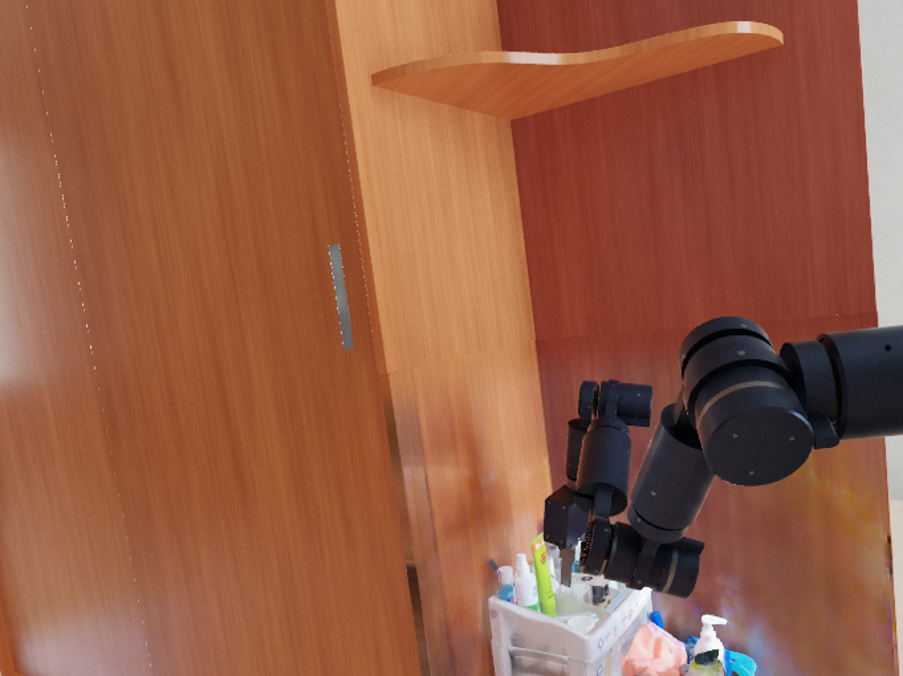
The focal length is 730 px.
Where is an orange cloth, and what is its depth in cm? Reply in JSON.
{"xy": [663, 663], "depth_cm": 128.1}
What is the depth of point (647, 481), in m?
0.829
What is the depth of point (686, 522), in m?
0.842
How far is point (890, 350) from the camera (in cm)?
64.6
